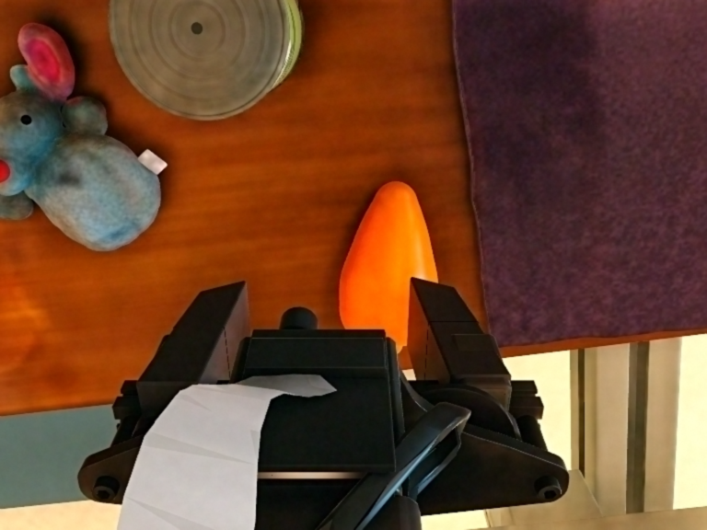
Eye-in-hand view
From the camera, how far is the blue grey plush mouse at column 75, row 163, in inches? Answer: 8.2 in
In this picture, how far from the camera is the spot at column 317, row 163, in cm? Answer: 22.6 cm
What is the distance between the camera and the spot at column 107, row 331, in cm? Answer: 24.8 cm
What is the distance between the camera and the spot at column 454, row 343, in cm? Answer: 15.4 cm
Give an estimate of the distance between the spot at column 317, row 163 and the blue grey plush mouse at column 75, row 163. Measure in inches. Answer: 3.1 in
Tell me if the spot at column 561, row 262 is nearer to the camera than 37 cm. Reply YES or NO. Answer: YES
